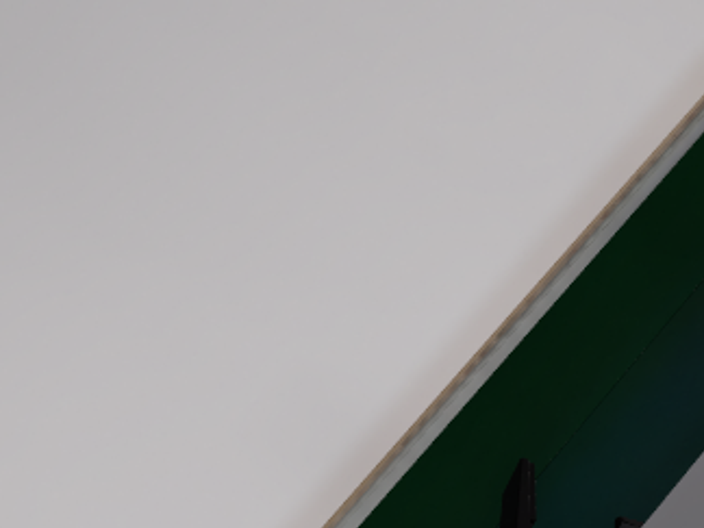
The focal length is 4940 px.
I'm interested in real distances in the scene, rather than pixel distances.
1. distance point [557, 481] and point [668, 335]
0.11m
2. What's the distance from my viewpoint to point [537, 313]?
2.00m
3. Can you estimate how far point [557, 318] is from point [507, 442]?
0.08m
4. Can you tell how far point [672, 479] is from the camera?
2.46m
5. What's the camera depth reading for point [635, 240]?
2.53m
